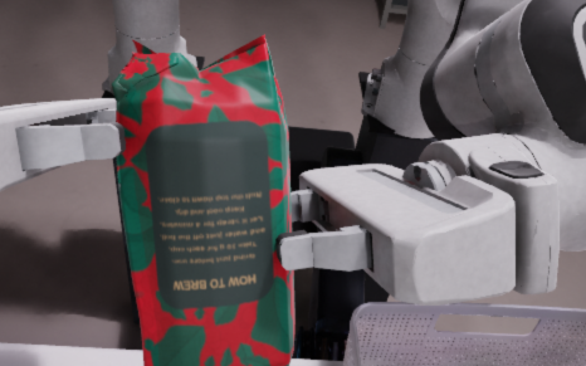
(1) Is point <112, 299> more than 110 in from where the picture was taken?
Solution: No
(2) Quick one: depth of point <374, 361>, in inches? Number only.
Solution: 21.7
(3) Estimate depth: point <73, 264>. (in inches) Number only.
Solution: 61.1
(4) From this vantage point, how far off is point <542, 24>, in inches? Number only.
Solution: 13.8
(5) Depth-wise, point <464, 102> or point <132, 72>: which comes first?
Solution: point <132, 72>
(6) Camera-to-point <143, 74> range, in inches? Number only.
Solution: 11.5
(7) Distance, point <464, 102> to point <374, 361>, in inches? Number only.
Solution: 10.9
